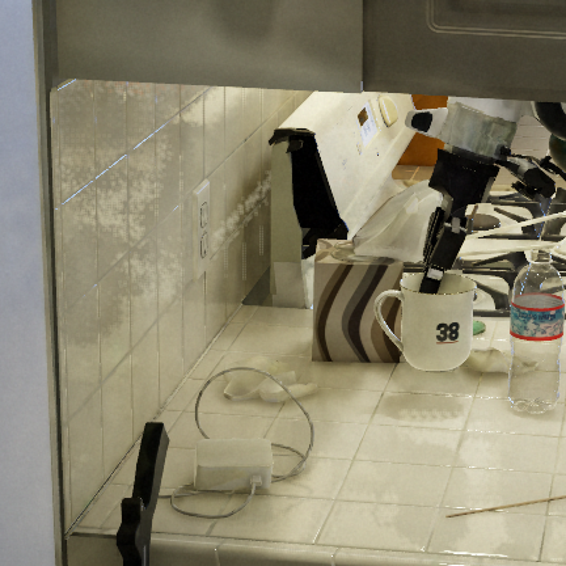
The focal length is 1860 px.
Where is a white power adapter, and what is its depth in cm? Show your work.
Position in the image: (231, 471)
Edge pixels: (193, 464), (272, 464)
Size in pixels = 272 - 193 = 79 px
Actual size ≈ 8.2 cm
Depth = focal length * actual size / size in pixels = 1860 * 8.2 / 79 = 193.1 cm
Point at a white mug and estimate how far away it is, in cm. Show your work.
Position in the image: (430, 330)
Edge pixels: (378, 322), (472, 322)
Size in pixels = 472 - 378 = 94 px
Actual size ≈ 10.9 cm
Depth = focal length * actual size / size in pixels = 1860 * 10.9 / 94 = 215.7 cm
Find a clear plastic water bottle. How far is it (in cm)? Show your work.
Position in the image: (547, 299)
Edge pixels: (533, 413), (539, 247)
Size in pixels = sqrt((539 - 533)^2 + (413 - 247)^2) = 166 px
Actual size ≈ 19.7 cm
Depth = focal length * actual size / size in pixels = 1860 * 19.7 / 166 = 220.7 cm
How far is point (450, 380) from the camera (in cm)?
231.1
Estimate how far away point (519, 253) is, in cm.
281.0
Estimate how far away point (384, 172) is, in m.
2.869
